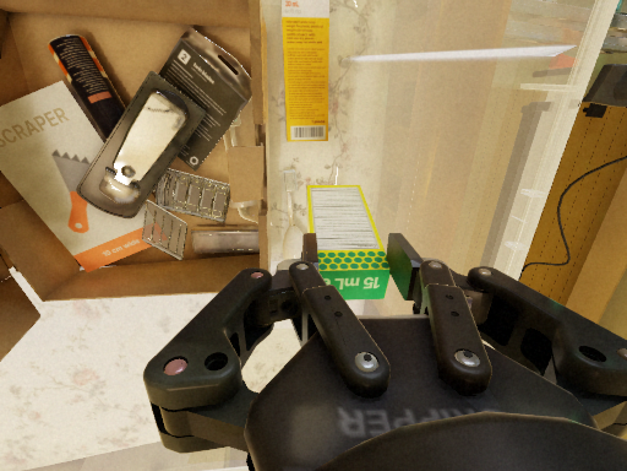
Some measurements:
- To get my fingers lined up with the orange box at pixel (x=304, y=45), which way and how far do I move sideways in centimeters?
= left by 2.3
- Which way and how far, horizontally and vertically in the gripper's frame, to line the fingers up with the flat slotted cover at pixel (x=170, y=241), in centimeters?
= left by 19.0, down by 7.4
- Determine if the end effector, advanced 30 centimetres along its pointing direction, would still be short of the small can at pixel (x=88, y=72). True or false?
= false
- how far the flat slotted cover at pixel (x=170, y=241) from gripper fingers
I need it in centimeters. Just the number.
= 27.3
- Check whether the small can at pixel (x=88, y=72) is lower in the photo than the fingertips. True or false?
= false
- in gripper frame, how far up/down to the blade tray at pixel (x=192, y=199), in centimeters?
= down by 2.5
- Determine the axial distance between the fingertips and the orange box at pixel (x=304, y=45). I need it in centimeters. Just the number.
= 19.6
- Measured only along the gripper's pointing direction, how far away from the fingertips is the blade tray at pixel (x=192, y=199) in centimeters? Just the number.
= 19.7
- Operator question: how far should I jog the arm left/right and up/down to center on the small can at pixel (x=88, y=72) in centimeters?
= left by 23.7, up by 10.8
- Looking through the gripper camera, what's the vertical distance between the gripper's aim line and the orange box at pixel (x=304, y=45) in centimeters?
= up by 13.4
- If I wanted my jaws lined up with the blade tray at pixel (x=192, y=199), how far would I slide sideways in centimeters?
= left by 16.0
